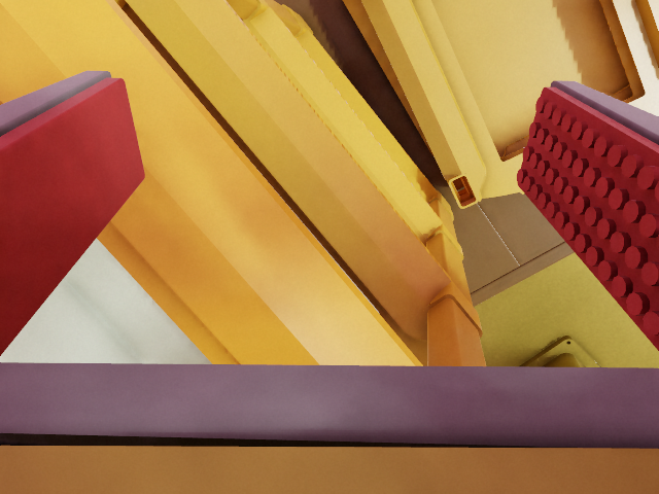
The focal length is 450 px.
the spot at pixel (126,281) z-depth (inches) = 13.4
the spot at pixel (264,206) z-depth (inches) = 5.9
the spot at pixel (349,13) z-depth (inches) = 22.2
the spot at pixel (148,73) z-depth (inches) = 5.6
